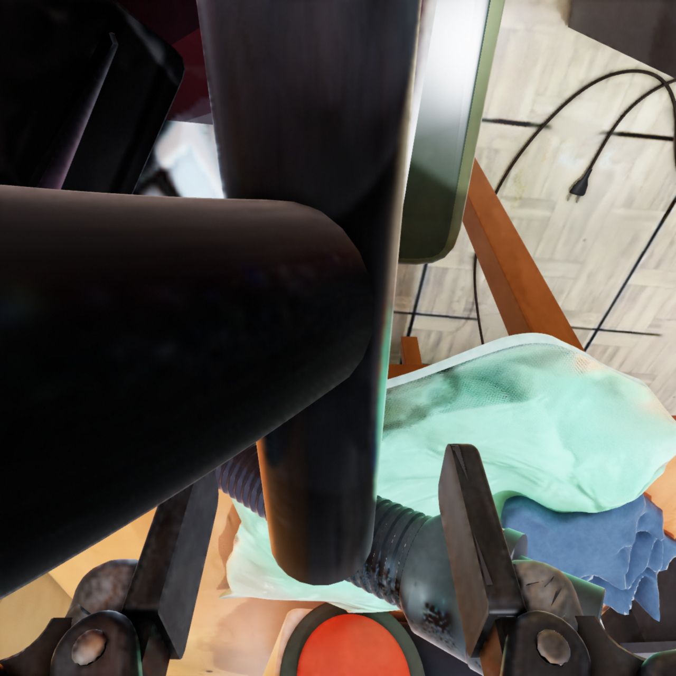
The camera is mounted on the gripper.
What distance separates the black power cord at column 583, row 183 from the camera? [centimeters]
The distance between the lens and the black power cord at column 583, row 183 is 89.6 cm.
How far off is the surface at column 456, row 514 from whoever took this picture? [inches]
The camera sees the surface at column 456, row 514 at a depth of 4.1 in.
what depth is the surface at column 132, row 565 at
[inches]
The range from the camera to the surface at column 132, row 565 is 3.5 in.
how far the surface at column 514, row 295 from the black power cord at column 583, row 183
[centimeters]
Going straight from the surface at column 514, row 295 to the black power cord at column 583, row 183 covers 57.5 cm.
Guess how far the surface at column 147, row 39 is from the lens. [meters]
Relative to the camera, the surface at column 147, row 39 sits at a depth of 0.156 m.
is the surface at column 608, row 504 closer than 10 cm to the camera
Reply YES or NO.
NO.
